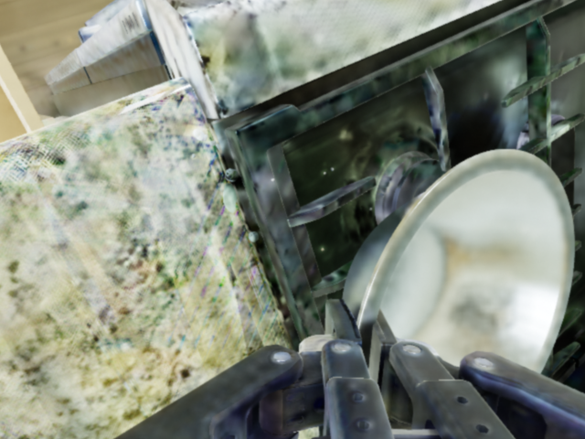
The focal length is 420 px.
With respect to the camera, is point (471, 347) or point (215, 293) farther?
point (215, 293)

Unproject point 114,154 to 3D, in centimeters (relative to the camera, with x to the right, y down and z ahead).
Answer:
(-9.7, -3.6, 22.9)

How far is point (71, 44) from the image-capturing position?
97.7 cm

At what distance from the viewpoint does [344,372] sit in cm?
10.9

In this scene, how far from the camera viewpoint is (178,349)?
277mm

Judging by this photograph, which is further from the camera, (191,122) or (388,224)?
(191,122)

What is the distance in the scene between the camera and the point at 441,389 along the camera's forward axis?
0.322ft

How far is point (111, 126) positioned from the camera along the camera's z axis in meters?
0.227

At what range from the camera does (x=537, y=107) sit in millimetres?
407

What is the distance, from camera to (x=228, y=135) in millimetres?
253

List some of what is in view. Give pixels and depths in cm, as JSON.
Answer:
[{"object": "stove grate", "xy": [249, 153], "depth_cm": 24.9}]

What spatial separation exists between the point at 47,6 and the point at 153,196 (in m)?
0.949

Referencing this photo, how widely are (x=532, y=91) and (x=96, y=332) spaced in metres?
0.391

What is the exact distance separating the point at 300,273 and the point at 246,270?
38 mm

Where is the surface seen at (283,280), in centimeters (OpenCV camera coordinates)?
(-0.6, 4.2, 29.2)

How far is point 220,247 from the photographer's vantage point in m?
0.278

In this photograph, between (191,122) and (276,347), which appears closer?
(276,347)

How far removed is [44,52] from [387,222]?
1.052 m
